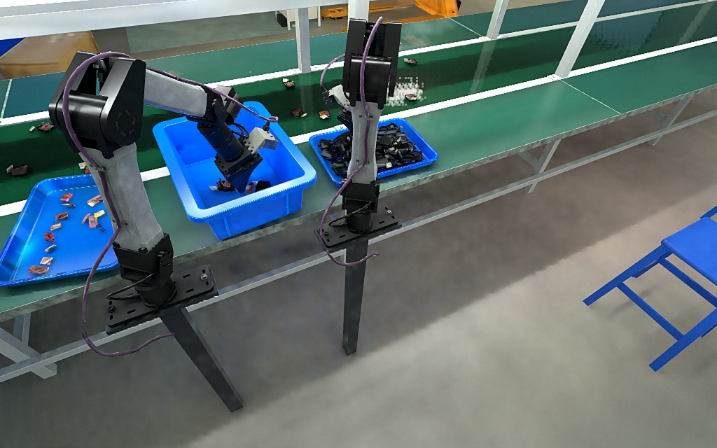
more distant of the surface at (650, 354) / the surface at (378, 111): the surface at (650, 354)
which nearer the surface at (540, 222) or the surface at (266, 367): the surface at (266, 367)
the surface at (192, 416) depth value: 4.1 ft
measured depth of the surface at (407, 385): 4.5 ft
distance from the surface at (266, 367) to the surface at (540, 222): 5.2 ft
